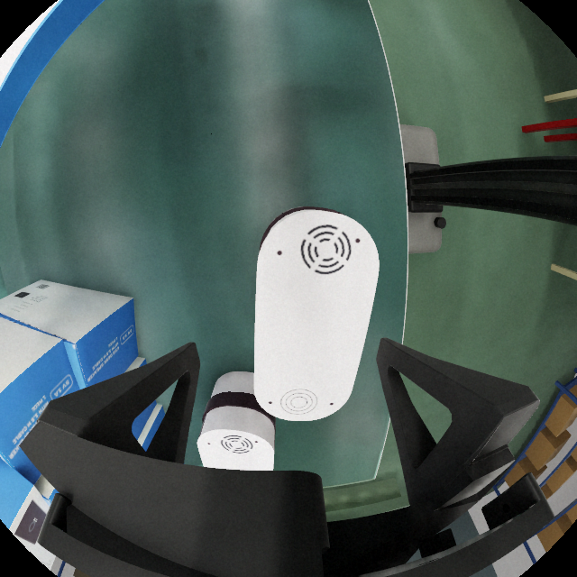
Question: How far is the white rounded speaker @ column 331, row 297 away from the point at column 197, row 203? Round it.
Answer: roughly 16 cm

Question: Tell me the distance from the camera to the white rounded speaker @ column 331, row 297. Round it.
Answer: roughly 16 cm

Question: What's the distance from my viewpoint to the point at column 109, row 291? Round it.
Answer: roughly 25 cm

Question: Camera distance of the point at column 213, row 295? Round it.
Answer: roughly 26 cm

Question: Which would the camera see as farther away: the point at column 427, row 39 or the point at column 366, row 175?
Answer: the point at column 427, row 39

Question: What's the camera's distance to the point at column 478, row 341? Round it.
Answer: roughly 119 cm

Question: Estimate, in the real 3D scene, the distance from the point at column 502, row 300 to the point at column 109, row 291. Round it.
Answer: roughly 169 cm

